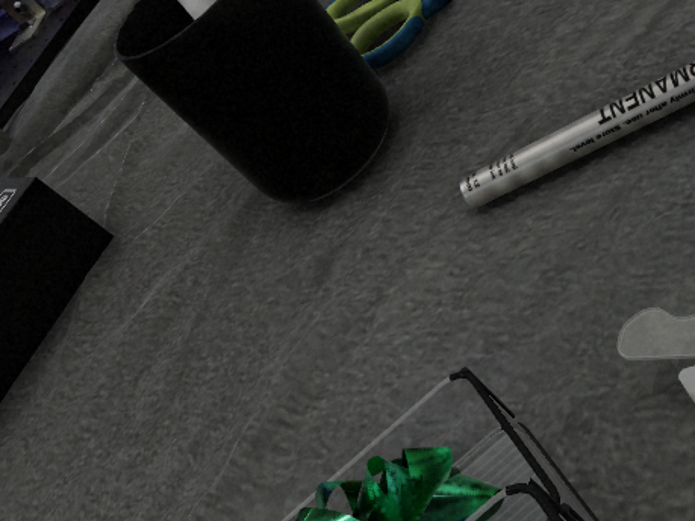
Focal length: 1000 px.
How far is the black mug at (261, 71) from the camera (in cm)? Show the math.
Actual size ~ 7.8 cm
Edge pixels: (201, 137), (323, 6)
Apparent size = sqrt((323 - 201)**2 + (137 - 6)**2) = 179 px
Distance from the camera = focal length * actual size / apparent size = 1000 * 7.8 / 179 = 43.6 cm
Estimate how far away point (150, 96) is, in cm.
67.9
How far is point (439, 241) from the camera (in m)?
0.394
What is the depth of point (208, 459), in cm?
39.5
